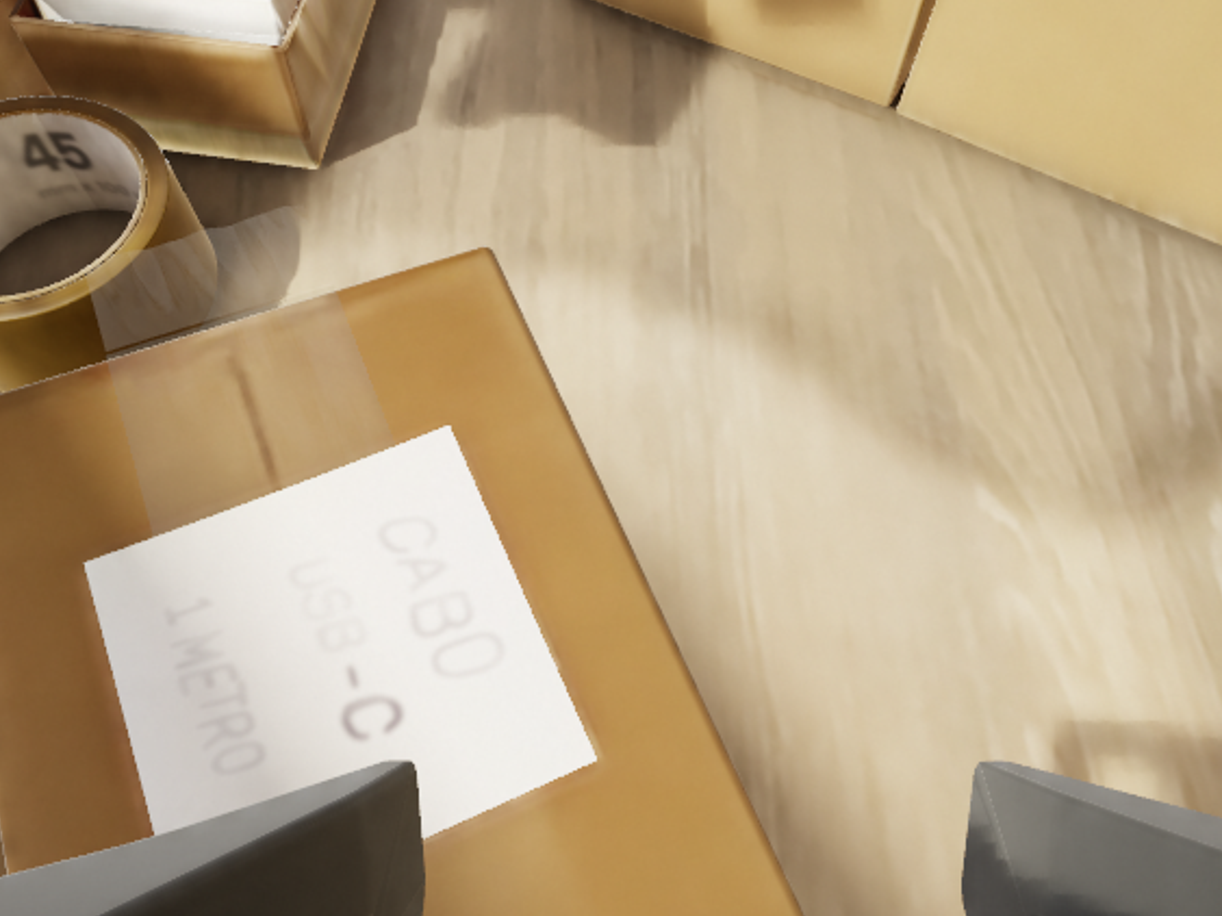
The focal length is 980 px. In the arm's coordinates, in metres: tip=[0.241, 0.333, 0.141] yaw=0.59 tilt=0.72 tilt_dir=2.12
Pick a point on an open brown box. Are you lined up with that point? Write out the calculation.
Open brown box: pixel (298, 79)
Going straight down, the gripper lands at: (657, 895)
Offset right in the picture: about -0.121 m
Offset up in the picture: about 0.280 m
Picture right, in the arm's axes = (cos(yaw), sin(yaw)) = (cos(0.59), sin(0.59)) = (0.831, 0.556)
Picture up, in the arm's axes = (-sin(yaw), cos(yaw)) = (-0.556, 0.831)
Move = offset right * picture right + offset up * picture up = -0.121 * (0.831, 0.556) + 0.280 * (-0.556, 0.831) = (-0.256, 0.165) m
New position = tip + move = (0.241, 0.333) + (-0.256, 0.165) = (-0.015, 0.498) m
Length of the move = sqrt((-0.256)^2 + 0.165^2) = 0.305 m
Lined up (within 0.02 m)? 0.305 >= 0.02, so no
